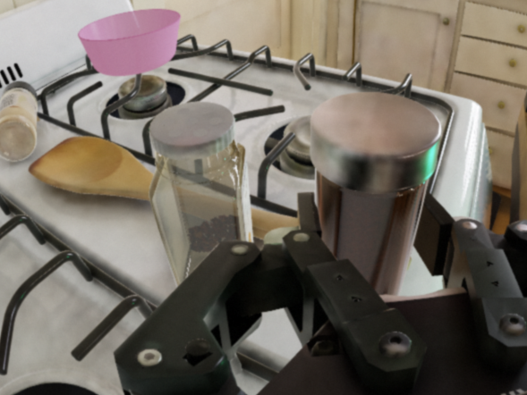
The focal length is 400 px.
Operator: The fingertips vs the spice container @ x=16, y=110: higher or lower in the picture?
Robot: lower
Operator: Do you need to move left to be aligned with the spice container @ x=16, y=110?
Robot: yes
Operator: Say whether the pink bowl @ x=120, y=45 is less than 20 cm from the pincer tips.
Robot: no
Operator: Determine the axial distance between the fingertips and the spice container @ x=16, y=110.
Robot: 16.8 cm
